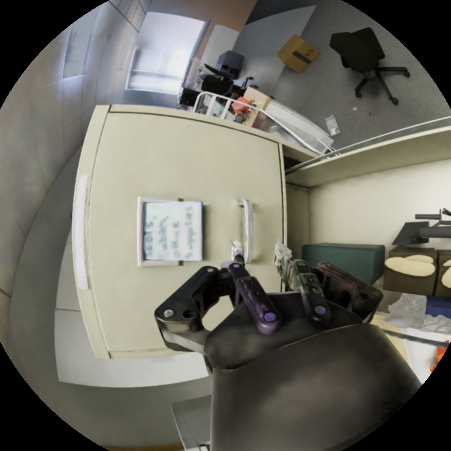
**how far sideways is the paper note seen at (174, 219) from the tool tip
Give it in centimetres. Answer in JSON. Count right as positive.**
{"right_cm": -9.7}

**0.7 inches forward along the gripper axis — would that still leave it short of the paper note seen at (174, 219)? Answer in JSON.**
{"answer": true}

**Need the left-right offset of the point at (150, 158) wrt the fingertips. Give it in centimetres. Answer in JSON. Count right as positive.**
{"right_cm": -13.4}

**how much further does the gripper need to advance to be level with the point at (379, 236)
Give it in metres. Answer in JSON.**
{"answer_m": 0.161}

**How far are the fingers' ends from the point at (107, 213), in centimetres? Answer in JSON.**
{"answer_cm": 18.4}

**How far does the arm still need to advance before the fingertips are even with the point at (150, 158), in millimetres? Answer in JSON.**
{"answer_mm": 58}

